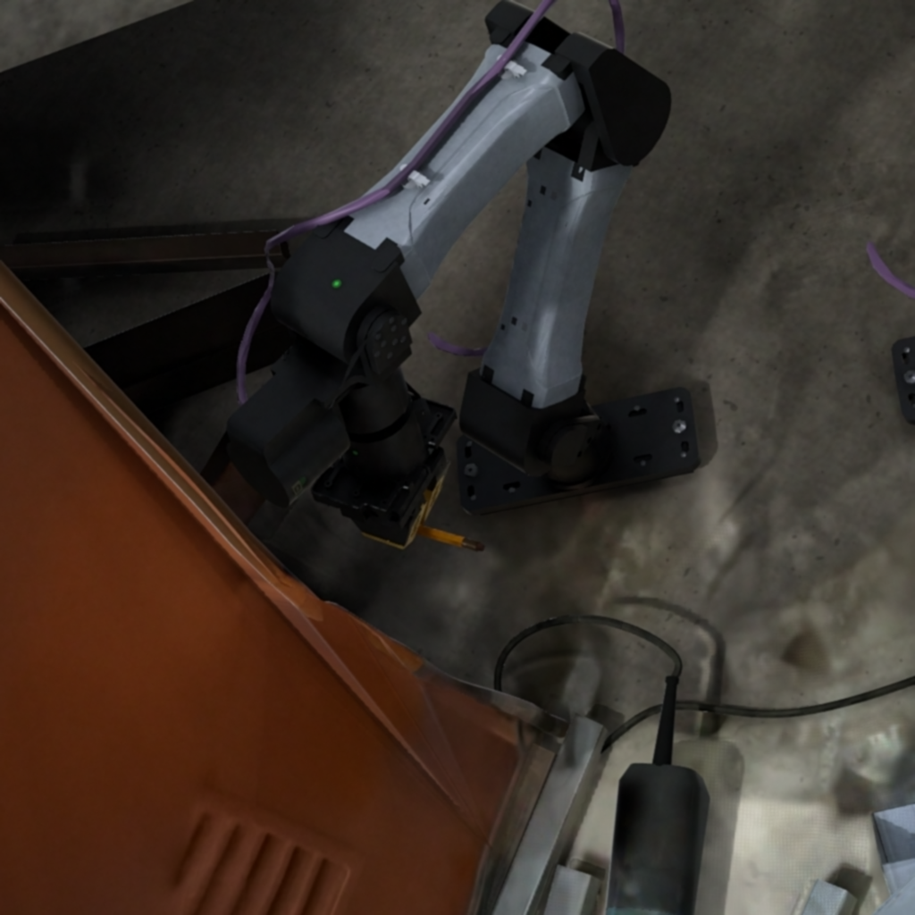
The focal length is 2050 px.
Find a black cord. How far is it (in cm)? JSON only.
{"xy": [799, 713], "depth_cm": 152.1}
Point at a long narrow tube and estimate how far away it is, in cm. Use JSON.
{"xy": [522, 877], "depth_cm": 153.0}
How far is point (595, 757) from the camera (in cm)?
155.6
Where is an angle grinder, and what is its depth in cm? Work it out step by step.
Position in the image: (671, 834)
Opposite edges: (617, 793), (709, 802)
Size in the image = √((709 − 617)² + (802 − 793)²) = 92 px
True size ≈ 6.8 cm
Distance from the camera = focal length × true size ÷ size in the image = 2050 × 6.8 ÷ 92 = 151.5 cm
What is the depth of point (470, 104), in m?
1.33
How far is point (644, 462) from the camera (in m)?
1.62
